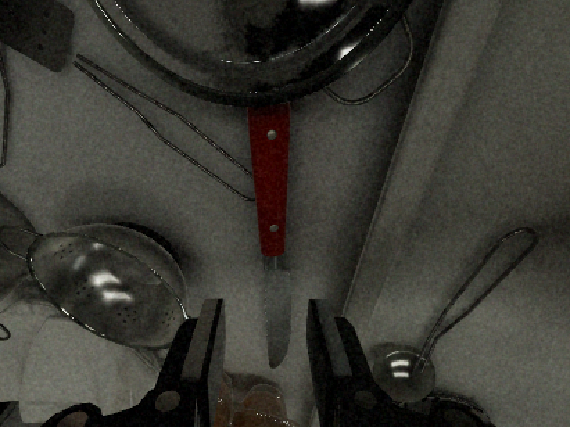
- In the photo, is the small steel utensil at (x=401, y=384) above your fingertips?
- Nope.
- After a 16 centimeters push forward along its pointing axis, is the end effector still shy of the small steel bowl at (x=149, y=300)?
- Nope.
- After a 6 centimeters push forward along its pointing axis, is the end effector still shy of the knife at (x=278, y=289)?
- Yep.
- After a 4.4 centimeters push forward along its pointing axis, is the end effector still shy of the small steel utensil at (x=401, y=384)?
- Yep.
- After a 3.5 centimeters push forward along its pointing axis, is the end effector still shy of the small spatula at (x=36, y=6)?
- Yep.
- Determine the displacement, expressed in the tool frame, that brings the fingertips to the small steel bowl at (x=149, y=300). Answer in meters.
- Left: 0.082 meters / down: 0.056 meters / forward: 0.095 meters.
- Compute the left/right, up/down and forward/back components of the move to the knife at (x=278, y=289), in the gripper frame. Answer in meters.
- Right: 0.007 meters / down: 0.035 meters / forward: 0.075 meters.
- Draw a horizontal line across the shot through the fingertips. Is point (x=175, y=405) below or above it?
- Below.
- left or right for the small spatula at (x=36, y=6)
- Left.
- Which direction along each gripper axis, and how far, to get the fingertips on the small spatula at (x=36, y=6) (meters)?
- Left: 0.095 meters / up: 0.111 meters / forward: 0.059 meters.
